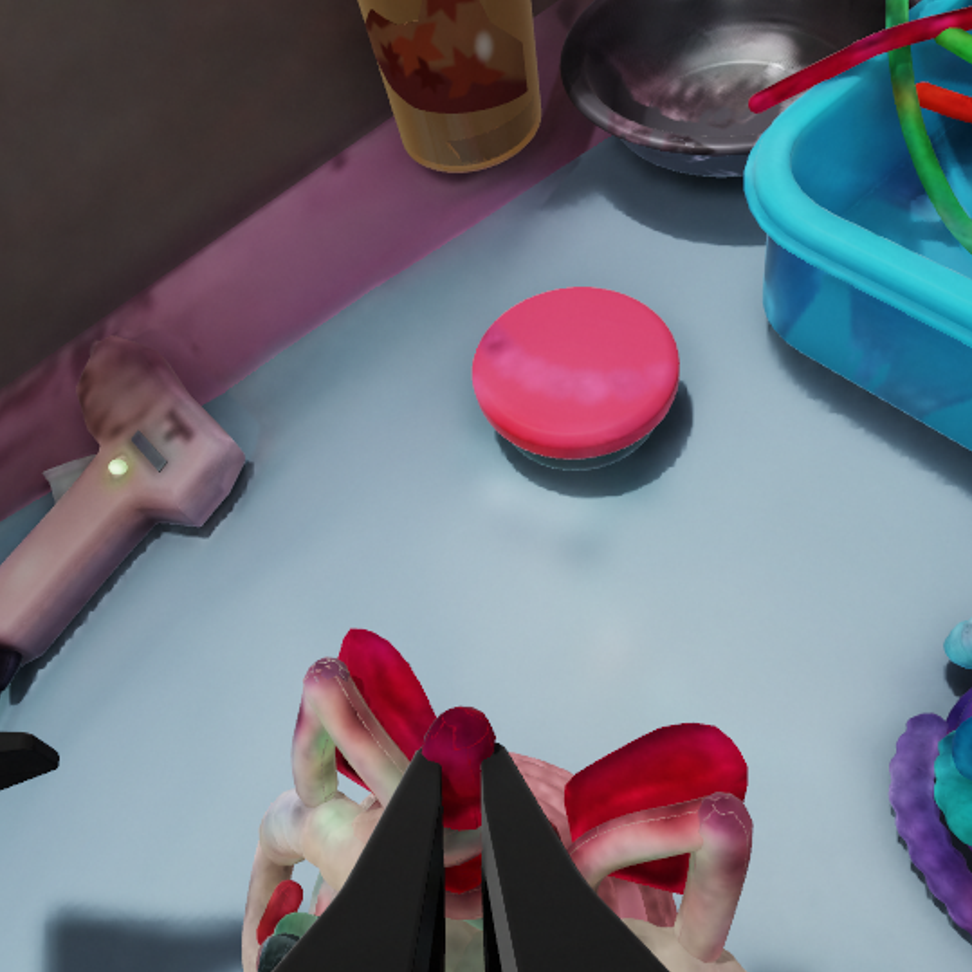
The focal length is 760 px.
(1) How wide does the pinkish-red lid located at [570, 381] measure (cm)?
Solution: 7.0
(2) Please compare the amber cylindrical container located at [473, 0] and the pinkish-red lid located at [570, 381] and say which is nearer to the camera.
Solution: pinkish-red lid
